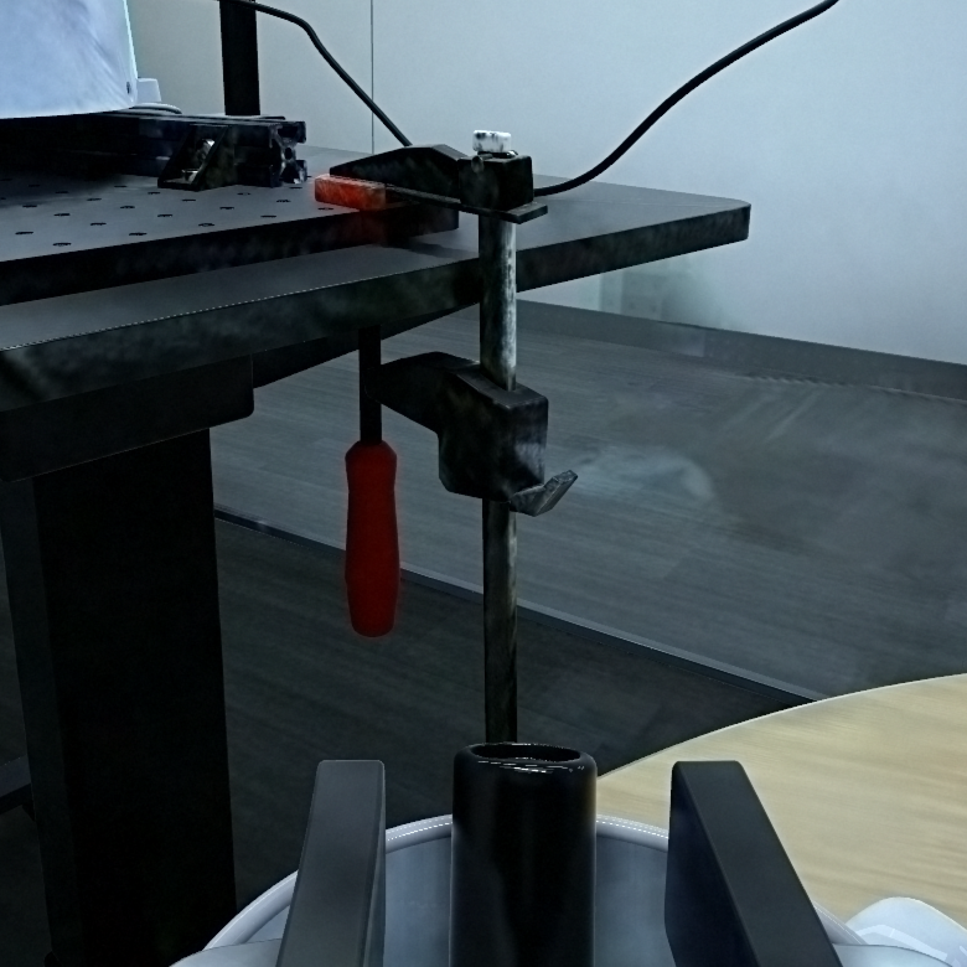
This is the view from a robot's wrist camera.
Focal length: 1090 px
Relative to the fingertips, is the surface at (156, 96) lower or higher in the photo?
In the photo, the surface at (156, 96) appears higher than the fingertips.

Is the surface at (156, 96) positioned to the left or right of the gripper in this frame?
Confirmed: left.

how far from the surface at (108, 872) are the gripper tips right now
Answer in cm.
I estimate 35.5 cm.

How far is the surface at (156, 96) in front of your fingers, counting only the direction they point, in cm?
Around 38.4 cm forward.

